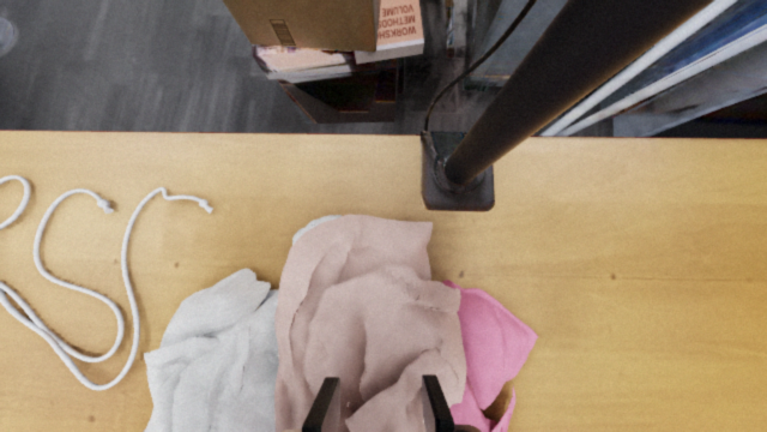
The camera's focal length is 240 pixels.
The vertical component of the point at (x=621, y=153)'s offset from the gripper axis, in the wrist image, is 175 millimeters up.
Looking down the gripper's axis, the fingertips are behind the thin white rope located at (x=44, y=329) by 119 millimeters.
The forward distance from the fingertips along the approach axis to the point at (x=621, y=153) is 120 millimeters.
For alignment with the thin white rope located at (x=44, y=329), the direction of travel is left.
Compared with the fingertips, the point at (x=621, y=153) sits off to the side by 261 millimeters to the right.
